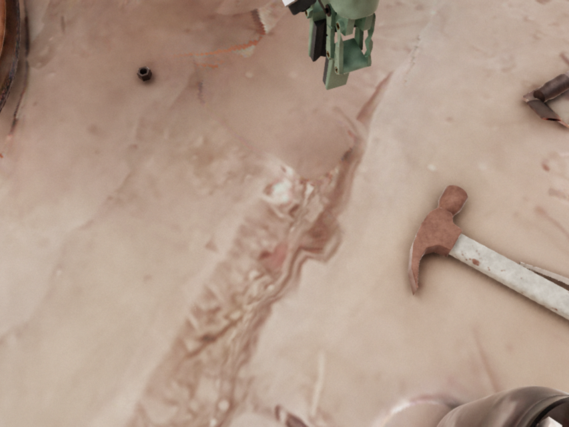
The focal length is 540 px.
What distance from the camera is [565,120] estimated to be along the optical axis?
61.2cm

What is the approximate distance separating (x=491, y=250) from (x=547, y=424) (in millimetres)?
251

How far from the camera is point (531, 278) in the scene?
52.9cm

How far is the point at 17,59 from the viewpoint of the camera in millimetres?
682

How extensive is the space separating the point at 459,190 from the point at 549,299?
0.14 m

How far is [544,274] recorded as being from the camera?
0.54 m

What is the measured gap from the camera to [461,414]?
435 mm

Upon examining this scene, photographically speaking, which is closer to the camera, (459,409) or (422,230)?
(459,409)

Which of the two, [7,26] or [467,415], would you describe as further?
[7,26]

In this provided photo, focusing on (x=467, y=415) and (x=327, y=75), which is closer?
(x=467, y=415)

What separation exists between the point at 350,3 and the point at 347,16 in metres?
0.01

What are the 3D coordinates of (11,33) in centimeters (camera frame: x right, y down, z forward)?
(-34.2, -22.5, 67.6)

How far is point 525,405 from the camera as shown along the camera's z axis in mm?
362

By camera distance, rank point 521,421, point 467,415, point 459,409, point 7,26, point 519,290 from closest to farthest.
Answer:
1. point 521,421
2. point 467,415
3. point 459,409
4. point 519,290
5. point 7,26

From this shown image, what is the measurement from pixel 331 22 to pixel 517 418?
1.117 ft

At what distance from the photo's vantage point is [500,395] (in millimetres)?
390

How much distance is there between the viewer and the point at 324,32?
0.54m

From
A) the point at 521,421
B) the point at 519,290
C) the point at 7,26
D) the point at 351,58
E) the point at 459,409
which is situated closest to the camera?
the point at 521,421

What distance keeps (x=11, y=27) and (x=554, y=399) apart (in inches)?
27.94

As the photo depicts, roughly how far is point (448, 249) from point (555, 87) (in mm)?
240

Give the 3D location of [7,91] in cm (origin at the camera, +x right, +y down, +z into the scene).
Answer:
(-33.3, -14.7, 64.9)

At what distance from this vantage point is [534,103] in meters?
0.61

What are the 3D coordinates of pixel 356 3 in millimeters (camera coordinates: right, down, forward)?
(57, -165, 423)
